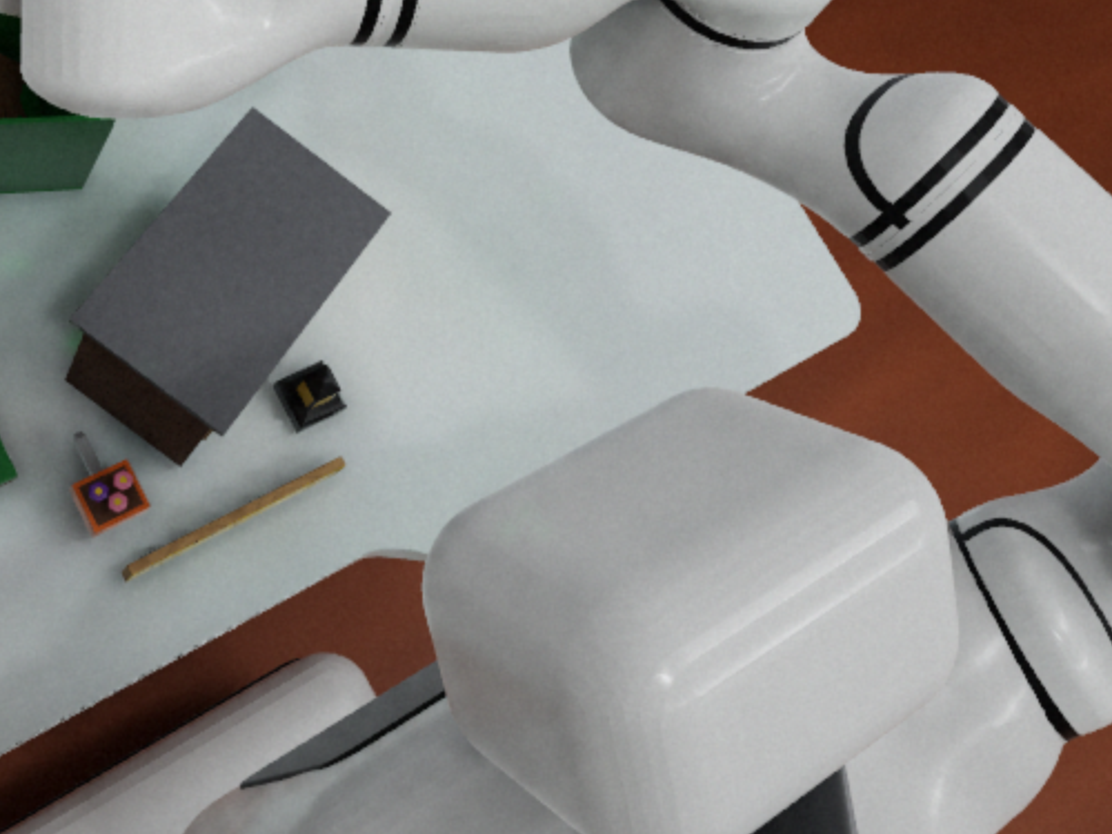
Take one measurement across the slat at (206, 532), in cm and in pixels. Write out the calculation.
Real span ≈ 15.3 cm
Edges: (122, 575), (344, 462)
Apparent span = √((344 - 122)² + (575 - 462)²) = 249 px
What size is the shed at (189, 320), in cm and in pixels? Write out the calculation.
Real span ≈ 20.1 cm
Edges: (115, 417), (316, 156)
Apparent span = √((316 - 115)² + (417 - 156)²) = 329 px
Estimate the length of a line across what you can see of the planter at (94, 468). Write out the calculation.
Real span ≈ 6.1 cm
Edges: (77, 433), (122, 523)
Apparent span = √((122 - 77)² + (523 - 433)²) = 101 px
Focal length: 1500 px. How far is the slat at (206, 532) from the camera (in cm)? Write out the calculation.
Depth = focal length × real span / apparent span = 1500 × 15.3 / 249 = 92.2 cm
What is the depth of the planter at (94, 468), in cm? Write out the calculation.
Depth = focal length × real span / apparent span = 1500 × 6.1 / 101 = 90.6 cm
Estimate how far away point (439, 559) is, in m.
0.375
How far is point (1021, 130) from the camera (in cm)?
49.1
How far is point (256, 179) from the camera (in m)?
0.887
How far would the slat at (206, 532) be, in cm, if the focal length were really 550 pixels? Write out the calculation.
Depth = focal length × real span / apparent span = 550 × 15.3 / 249 = 33.8 cm
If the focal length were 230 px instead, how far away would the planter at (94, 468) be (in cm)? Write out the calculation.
Depth = focal length × real span / apparent span = 230 × 6.1 / 101 = 13.9 cm
